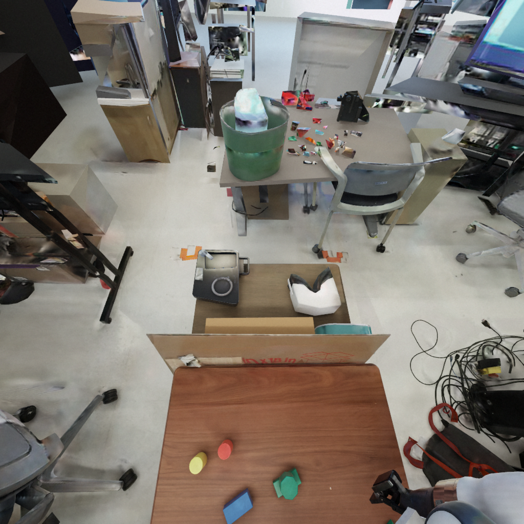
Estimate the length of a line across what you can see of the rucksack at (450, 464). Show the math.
Physical size: about 30.2 cm
Edge pixels: (431, 485), (475, 439)
Size in the image = sqrt((475 - 431)^2 + (485 - 439)^2) = 64 px
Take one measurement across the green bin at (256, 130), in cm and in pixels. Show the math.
Physical size: about 32.8 cm
Edge pixels: (223, 139), (287, 128)
Size in the image = sqrt((287 - 223)^2 + (139 - 128)^2) = 65 px
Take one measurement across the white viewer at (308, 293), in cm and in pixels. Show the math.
Physical size: about 17.8 cm
Edge pixels: (290, 297), (337, 288)
Size in the image = sqrt((337 - 290)^2 + (297 - 288)^2) = 48 px
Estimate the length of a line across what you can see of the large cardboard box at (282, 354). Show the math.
Physical size: about 60.2 cm
Edge pixels: (159, 354), (373, 354)
Size in the image = 373 - 159 = 214 px
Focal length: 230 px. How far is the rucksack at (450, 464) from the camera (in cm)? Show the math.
Depth = focal length * physical size / size in the image = 230 * 30.2 / 64 = 108.5 cm
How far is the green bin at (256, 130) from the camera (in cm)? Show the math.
Depth = focal length * physical size / size in the image = 230 * 32.8 / 65 = 116.1 cm
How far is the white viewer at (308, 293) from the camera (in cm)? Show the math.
Depth = focal length * physical size / size in the image = 230 * 17.8 / 48 = 85.3 cm
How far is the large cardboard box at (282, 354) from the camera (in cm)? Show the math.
Depth = focal length * physical size / size in the image = 230 * 60.2 / 214 = 64.7 cm
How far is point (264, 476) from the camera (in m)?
0.56
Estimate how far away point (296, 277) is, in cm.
87.8
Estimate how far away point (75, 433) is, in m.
1.09
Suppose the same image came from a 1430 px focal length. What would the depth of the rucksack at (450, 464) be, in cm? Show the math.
Depth = focal length * physical size / size in the image = 1430 * 30.2 / 64 = 674.8 cm
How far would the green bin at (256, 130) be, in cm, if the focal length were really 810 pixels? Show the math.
Depth = focal length * physical size / size in the image = 810 * 32.8 / 65 = 408.7 cm
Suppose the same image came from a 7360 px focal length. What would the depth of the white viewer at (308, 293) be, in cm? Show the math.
Depth = focal length * physical size / size in the image = 7360 * 17.8 / 48 = 2729.3 cm
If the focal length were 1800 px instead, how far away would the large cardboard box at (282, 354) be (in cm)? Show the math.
Depth = focal length * physical size / size in the image = 1800 * 60.2 / 214 = 506.4 cm
